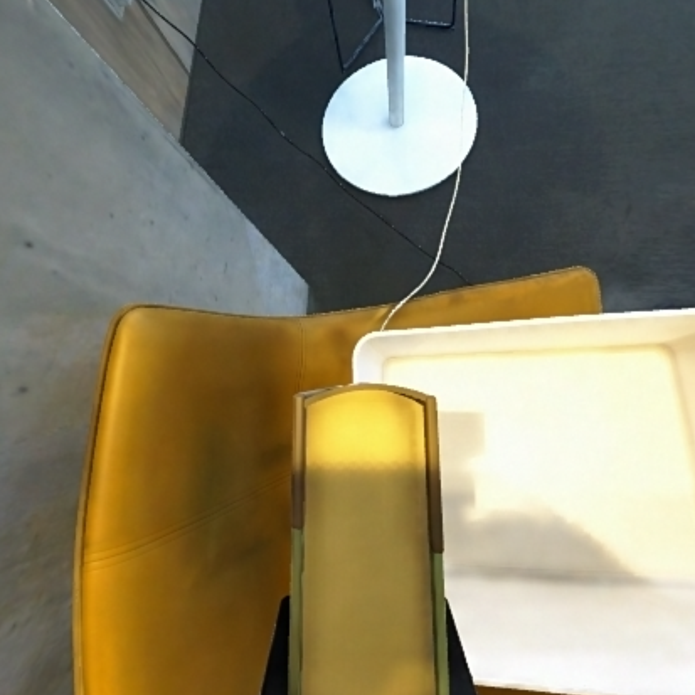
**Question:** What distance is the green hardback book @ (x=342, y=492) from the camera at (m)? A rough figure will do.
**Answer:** I'd estimate 0.09 m.

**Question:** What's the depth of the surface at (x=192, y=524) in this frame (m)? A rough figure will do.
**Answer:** Approximately 0.29 m.

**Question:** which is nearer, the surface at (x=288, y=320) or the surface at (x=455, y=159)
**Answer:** The surface at (x=288, y=320) is closer to the camera.

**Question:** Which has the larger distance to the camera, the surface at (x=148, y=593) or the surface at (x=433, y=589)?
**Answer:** I think the surface at (x=148, y=593).

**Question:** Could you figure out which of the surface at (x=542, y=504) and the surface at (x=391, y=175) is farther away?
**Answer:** The surface at (x=391, y=175).

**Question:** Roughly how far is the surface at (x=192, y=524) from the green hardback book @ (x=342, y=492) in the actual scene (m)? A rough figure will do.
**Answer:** About 0.26 m.

